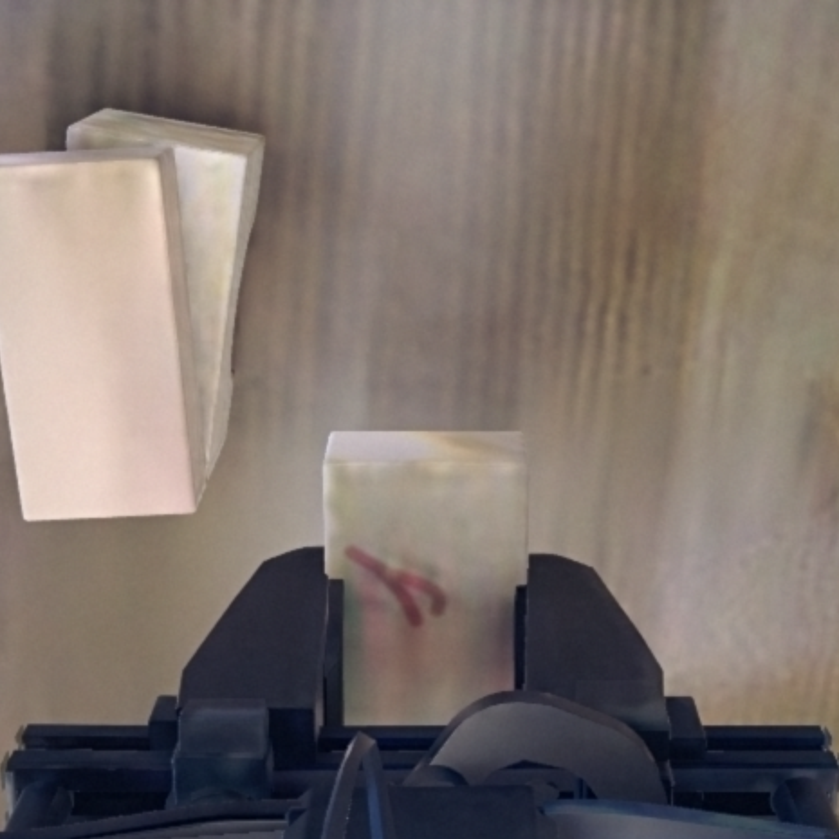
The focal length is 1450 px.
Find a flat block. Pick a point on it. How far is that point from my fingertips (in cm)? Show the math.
Where the fingertips would meet: at (426, 627), depth ≈ 21.8 cm
Flat block: at (71, 226), depth ≈ 22.5 cm
Forward = object depth − fingertip depth = 22.5 − 21.8 = 0.7 cm
Right of the fingertips ≈ -5.5 cm
Down from the fingertips ≈ -6.2 cm
Total distance = √(forward² + right² + down²) = √(0.7² + (-5.5)² + (-6.2)²) = 8.3 cm
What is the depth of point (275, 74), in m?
0.262
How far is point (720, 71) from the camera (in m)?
0.263
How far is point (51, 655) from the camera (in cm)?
29.9
